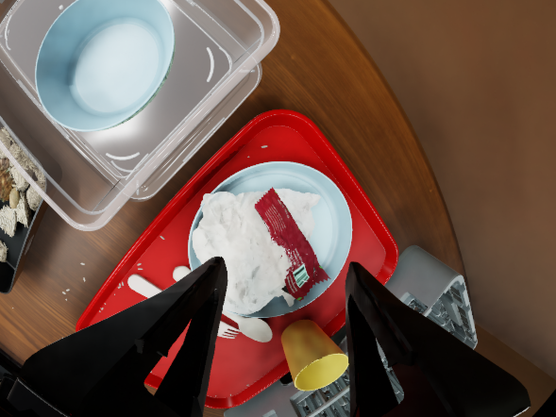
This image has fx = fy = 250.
**Question:** Find the depth of the yellow cup at <315, 372>. Answer in a sentence.
**Answer:** The yellow cup at <315, 372> has a depth from the camera of 0.297 m.

**Question:** Find the depth of point <428, 245>. Answer in a sentence.
**Answer:** Point <428, 245> has a depth from the camera of 0.388 m.

**Question:** Find the depth of the light blue empty bowl at <109, 82>. Answer in a sentence.
**Answer:** The light blue empty bowl at <109, 82> has a depth from the camera of 0.166 m.

**Question:** Find the depth of the dark red wrapper at <278, 213>. Answer in a sentence.
**Answer:** The dark red wrapper at <278, 213> has a depth from the camera of 0.250 m.

**Question:** Find the depth of point <214, 145>. Answer in a sentence.
**Answer:** Point <214, 145> has a depth from the camera of 0.237 m.

**Question:** Find the depth of point <534, 232>. Answer in a sentence.
**Answer:** Point <534, 232> has a depth from the camera of 0.210 m.

**Question:** Which one is closer up, the white utensil at <146, 291> or point <497, 50>? Answer in a sentence.
**Answer:** In the comparison between the white utensil at <146, 291> and point <497, 50>, the closer to the camera is point <497, 50>.

